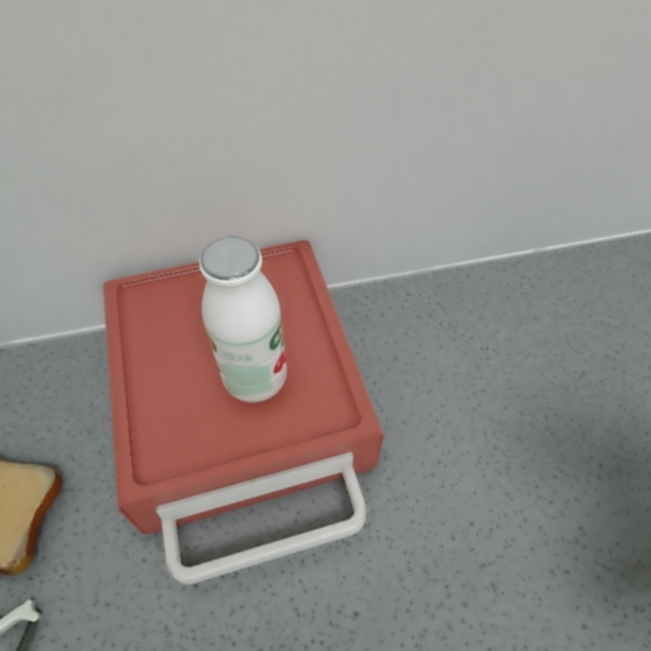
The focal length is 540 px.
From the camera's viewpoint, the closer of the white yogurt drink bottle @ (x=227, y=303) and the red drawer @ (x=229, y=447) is the white yogurt drink bottle.
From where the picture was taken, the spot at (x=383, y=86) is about 40.8 centimetres away.
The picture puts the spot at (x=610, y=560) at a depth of 42.4 centimetres.
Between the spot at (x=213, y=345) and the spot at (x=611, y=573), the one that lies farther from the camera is the spot at (x=611, y=573).
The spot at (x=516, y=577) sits 41.7 centimetres from the camera.
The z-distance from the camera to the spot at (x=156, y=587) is 41.1 centimetres.
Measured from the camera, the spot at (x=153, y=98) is 37.4 centimetres away.
